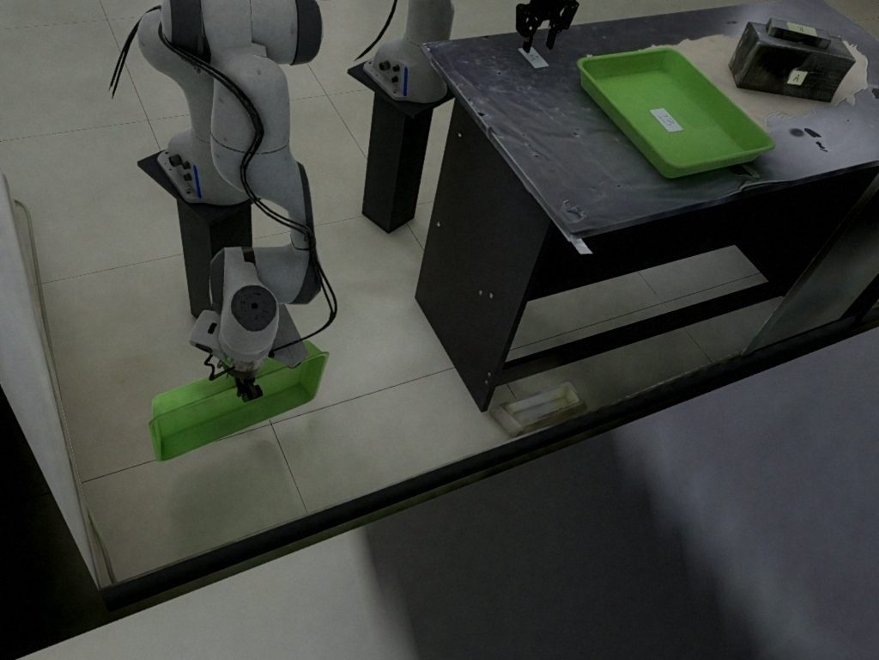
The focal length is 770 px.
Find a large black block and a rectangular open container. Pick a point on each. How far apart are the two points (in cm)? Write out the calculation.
Large black block: pixel (801, 71), depth ≈ 167.8 cm
Rectangular open container: pixel (513, 416), depth ≈ 190.2 cm
Offset in the image plane ≈ 98.2 cm
Depth offset = 190.2 − 167.8 = 22.4 cm
Total distance = √(offset in the image plane² + depth offset²) = √(98.2² + 22.4²) = 100.7 cm
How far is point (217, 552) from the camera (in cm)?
151.6
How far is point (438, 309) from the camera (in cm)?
201.1
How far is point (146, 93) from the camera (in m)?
2.523
